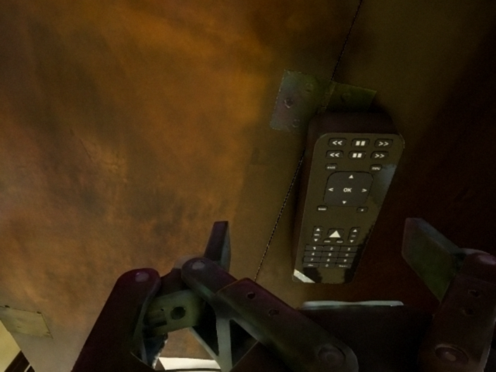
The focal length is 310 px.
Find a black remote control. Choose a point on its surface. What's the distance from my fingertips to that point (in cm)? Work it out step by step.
Where the fingertips would meet: at (311, 226), depth ≈ 16.9 cm
Black remote control: at (335, 246), depth ≈ 25.8 cm
Forward = object depth − fingertip depth = 25.8 − 16.9 = 8.9 cm
Right of the fingertips ≈ 3.7 cm
Down from the fingertips ≈ 2.8 cm
Straight-line distance = √(forward² + right² + down²) = √(8.9² + 3.7² + 2.8²) = 10.0 cm
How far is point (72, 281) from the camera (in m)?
0.374
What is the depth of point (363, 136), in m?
0.191
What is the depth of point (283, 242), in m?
0.301
